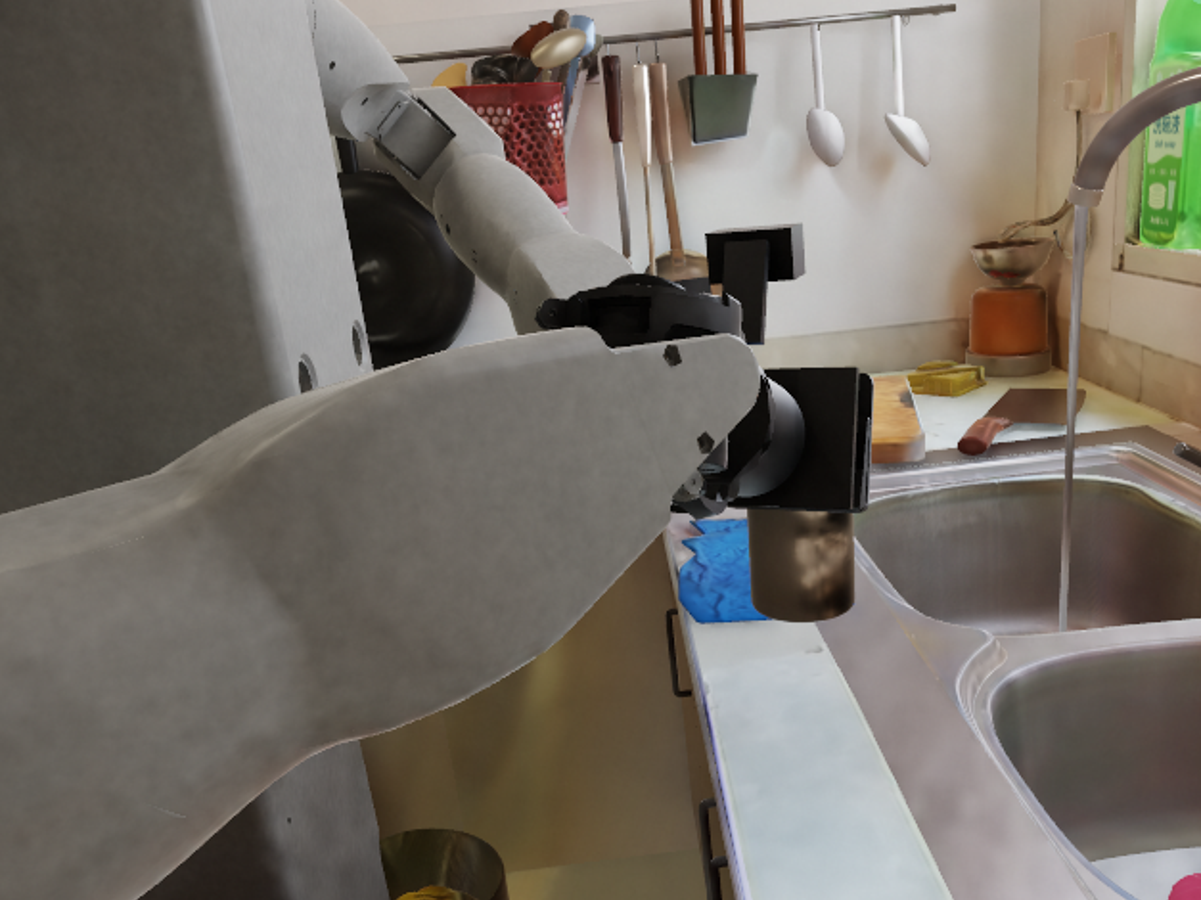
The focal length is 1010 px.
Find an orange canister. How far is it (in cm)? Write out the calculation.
Position in the image: (1021, 326)
Opposite edges: (1008, 285), (1008, 376)
Apparent size = 376 - 285 = 91 px
Physical size ~ 12.2 cm
Distance from the camera = focal length * physical size / apparent size = 1010 * 12.2 / 91 = 135.4 cm
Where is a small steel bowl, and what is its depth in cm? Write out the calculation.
Position in the image: (1004, 257)
Opposite edges: (975, 261), (1047, 261)
Apparent size = 1047 - 975 = 72 px
Physical size ~ 9.2 cm
Distance from the camera = focal length * physical size / apparent size = 1010 * 9.2 / 72 = 129.1 cm
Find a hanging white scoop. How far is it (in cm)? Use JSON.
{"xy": [910, 140], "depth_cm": 133.2}
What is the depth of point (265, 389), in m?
0.485
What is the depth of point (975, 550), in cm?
104.8
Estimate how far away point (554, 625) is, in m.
0.289
